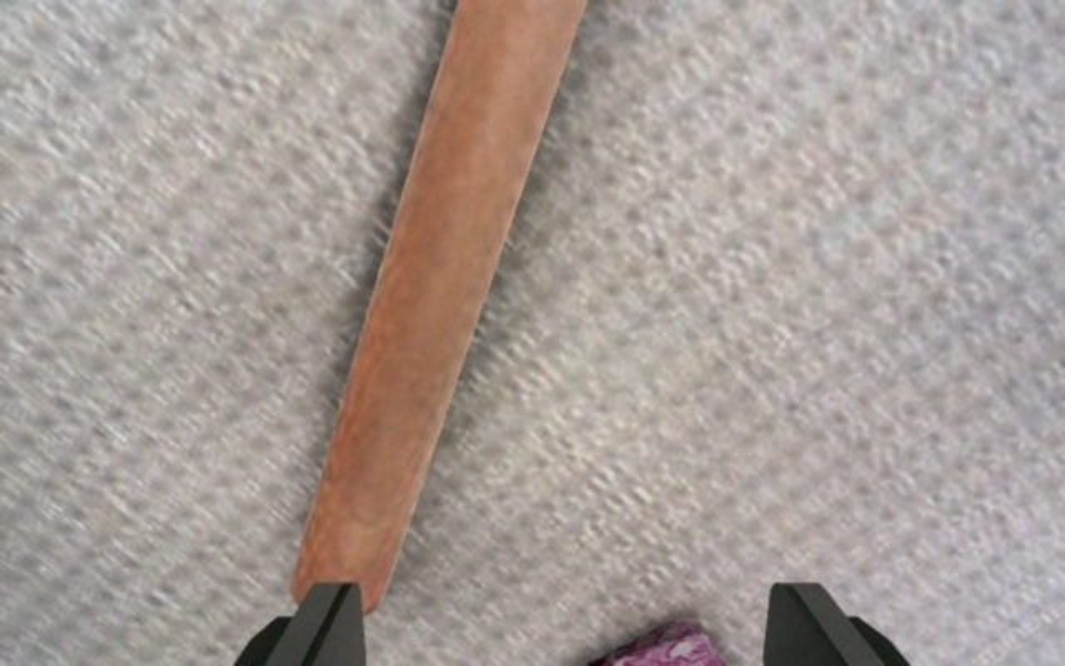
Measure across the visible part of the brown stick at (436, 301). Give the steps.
Real span ≈ 2.4 cm
Endpoints: (376, 281), (478, 316)
Apparent span = sqrt((478 - 376)^2 + (316 - 281)^2) = 108 px
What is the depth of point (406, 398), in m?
0.122
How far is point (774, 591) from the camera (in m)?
0.093
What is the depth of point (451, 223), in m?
0.113
